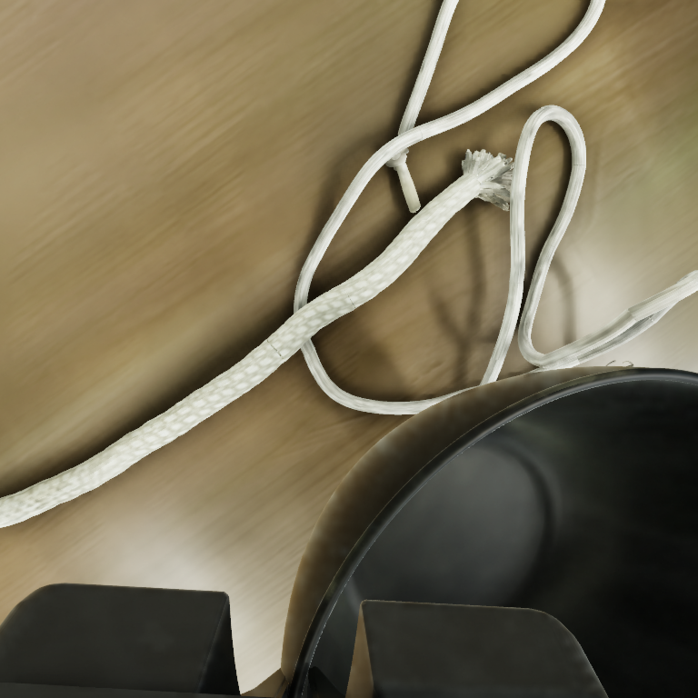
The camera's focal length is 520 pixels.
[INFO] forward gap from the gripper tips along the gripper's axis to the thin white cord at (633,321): 8.5cm.
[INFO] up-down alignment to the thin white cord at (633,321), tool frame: Up by 8.1cm.
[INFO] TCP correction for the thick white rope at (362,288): Right by 2.2cm / up by 8.7cm.
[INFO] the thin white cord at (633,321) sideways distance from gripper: Right by 12.3cm.
